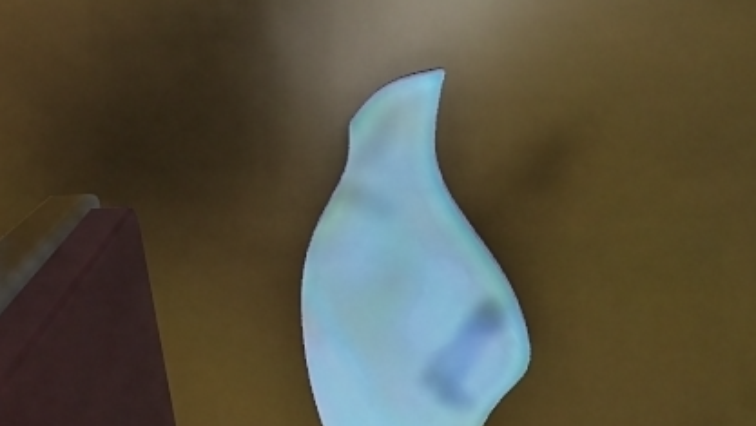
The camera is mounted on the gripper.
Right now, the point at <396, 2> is 6.6 cm from the gripper tips.
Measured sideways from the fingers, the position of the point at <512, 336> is 1.0 cm right.
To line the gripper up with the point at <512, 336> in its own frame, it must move 2.9 cm down.
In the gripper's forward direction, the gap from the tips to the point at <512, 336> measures 5.9 cm.
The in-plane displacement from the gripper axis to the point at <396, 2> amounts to 0.6 cm left and 1.5 cm up.
